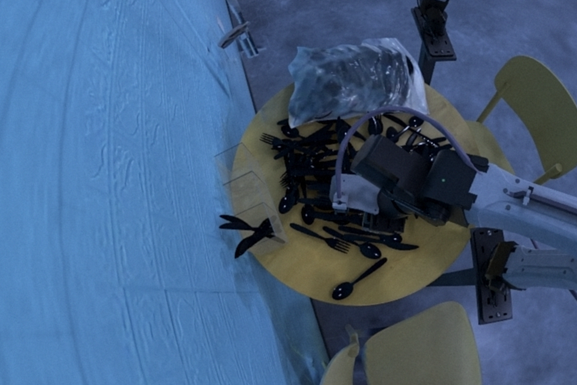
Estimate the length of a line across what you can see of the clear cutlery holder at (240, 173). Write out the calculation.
True size ≈ 24.2 cm
Edges: (229, 147), (269, 251)
Size in pixels = √((269 - 229)² + (251 - 147)²) = 111 px
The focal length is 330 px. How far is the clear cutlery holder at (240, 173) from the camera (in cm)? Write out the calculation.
Depth = focal length × true size / size in pixels = 330 × 24.2 / 111 = 71.9 cm
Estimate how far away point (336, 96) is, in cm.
71.2
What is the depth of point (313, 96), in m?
0.730
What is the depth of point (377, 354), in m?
0.873
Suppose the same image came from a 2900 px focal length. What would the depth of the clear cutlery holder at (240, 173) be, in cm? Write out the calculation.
Depth = focal length × true size / size in pixels = 2900 × 24.2 / 111 = 632.3 cm
